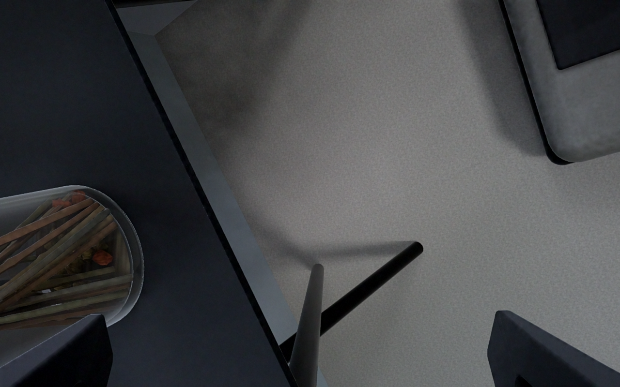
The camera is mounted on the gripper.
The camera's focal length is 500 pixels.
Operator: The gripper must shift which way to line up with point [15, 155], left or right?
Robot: left
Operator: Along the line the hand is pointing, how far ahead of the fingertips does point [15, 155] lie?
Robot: 26.1 cm
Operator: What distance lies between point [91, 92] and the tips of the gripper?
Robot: 28.0 cm
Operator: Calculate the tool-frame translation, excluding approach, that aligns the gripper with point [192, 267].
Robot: 7.1 cm to the left, 11.0 cm down
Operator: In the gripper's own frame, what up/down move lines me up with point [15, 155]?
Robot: 6.2 cm down
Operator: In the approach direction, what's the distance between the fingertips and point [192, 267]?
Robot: 18.1 cm
